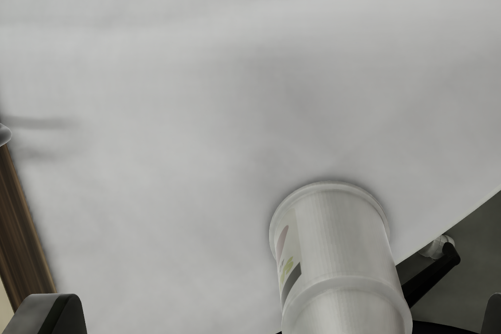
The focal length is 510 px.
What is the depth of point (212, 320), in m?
0.213
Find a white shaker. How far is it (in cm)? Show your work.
Pixel: (328, 243)
Edge pixels: (280, 296), (399, 279)
Size in the image = sqrt((399 - 280)^2 + (296 - 279)^2) = 120 px
Actual size: about 3.6 cm
Depth = focal length * actual size / size in the image = 510 * 3.6 / 120 = 15.3 cm
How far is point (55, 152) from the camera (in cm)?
18.9
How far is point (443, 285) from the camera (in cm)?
107.4
